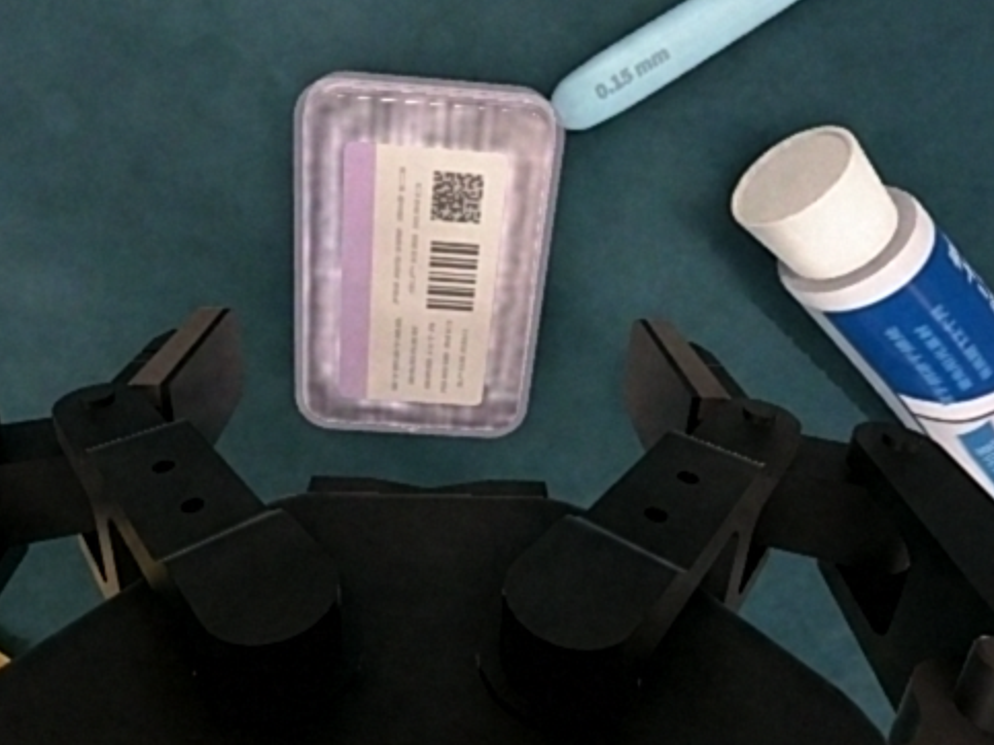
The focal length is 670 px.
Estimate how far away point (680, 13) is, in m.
0.167
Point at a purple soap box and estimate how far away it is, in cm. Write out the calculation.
Position in the image: (441, 233)
Edges: (411, 434), (432, 78)
Size in the image = sqrt((432 - 411)**2 + (434 - 78)**2) = 357 px
Actual size ~ 9.4 cm
Distance from the camera = focal length * actual size / size in the image = 670 * 9.4 / 357 = 17.6 cm
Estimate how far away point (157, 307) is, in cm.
19.9
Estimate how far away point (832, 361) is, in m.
0.212
